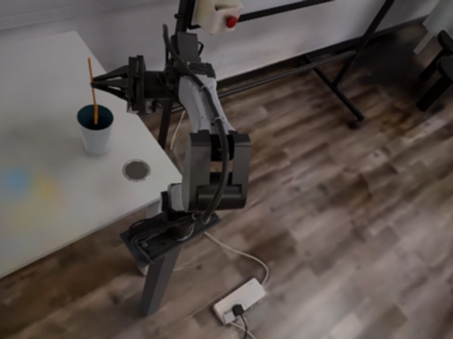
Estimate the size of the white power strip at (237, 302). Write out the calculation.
True size ≈ 22.8 cm
Opposite edges: (218, 316), (261, 286)
Size in the image = sqrt((261 - 218)^2 + (316 - 286)^2) = 52 px
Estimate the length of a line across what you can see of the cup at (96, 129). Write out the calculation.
True size ≈ 7.9 cm
Opposite edges: (81, 134), (112, 124)
Size in the image = sqrt((112 - 81)^2 + (134 - 124)^2) = 33 px
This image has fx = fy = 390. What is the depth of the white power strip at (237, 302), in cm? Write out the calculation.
Depth = focal length * true size / size in the image = 390 * 22.8 / 52 = 171.0 cm
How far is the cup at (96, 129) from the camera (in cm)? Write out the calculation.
Depth = focal length * true size / size in the image = 390 * 7.9 / 33 = 93.4 cm
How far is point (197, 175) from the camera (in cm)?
56.9
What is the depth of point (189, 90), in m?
0.668
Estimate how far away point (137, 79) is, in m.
0.770
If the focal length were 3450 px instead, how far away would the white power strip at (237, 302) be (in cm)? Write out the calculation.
Depth = focal length * true size / size in the image = 3450 * 22.8 / 52 = 1512.7 cm
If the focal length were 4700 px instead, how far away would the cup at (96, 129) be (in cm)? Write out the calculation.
Depth = focal length * true size / size in the image = 4700 * 7.9 / 33 = 1125.2 cm
